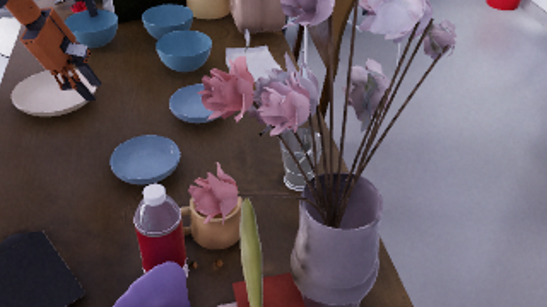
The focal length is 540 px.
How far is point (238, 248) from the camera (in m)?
0.95
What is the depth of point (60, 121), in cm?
123.4
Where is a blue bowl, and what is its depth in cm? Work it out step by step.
Position in the image: (190, 48)
Edges: (157, 51), (210, 51)
Span in the image = 210 - 157 = 53 px
Actual span ≈ 13.2 cm
Depth = focal length × actual span / span in the image = 540 × 13.2 / 53 = 134.5 cm
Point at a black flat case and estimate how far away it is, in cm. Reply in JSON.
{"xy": [36, 280], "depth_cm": 86.9}
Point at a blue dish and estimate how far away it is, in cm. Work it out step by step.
Position in the image: (154, 161)
Edges: (111, 159), (179, 159)
Span in the image = 179 - 111 = 68 px
Actual span ≈ 13.6 cm
Depth = focal length × actual span / span in the image = 540 × 13.6 / 68 = 108.0 cm
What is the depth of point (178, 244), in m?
0.83
